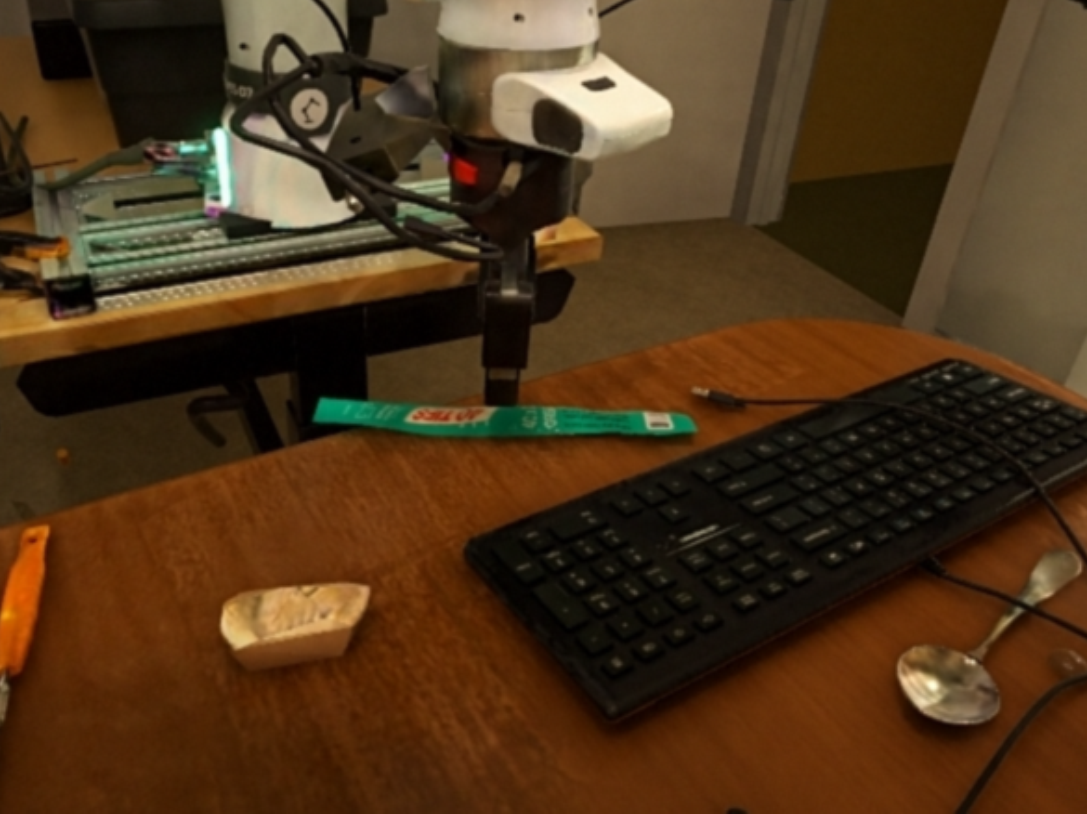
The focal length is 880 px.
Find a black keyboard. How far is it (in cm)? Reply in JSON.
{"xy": [615, 608], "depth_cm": 44.9}
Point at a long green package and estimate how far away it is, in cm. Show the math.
Position in the image: (649, 424)
Opposite edges: (316, 414), (696, 428)
Apparent size = √((696 − 316)² + (428 − 414)²) = 380 px
True size ≈ 26.1 cm
Depth = focal length × true size / apparent size = 880 × 26.1 / 380 = 60.4 cm
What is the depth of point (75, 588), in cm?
47.9
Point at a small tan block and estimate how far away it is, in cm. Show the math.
Position in the image: (324, 619)
Opposite edges: (221, 633), (360, 620)
Apparent size = √((360 − 221)² + (633 − 620)²) = 140 px
True size ≈ 6.7 cm
Depth = focal length × true size / apparent size = 880 × 6.7 / 140 = 42.1 cm
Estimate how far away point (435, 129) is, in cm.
48.6
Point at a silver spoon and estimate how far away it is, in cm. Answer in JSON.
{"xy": [959, 681], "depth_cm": 43.9}
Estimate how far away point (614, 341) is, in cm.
228.3
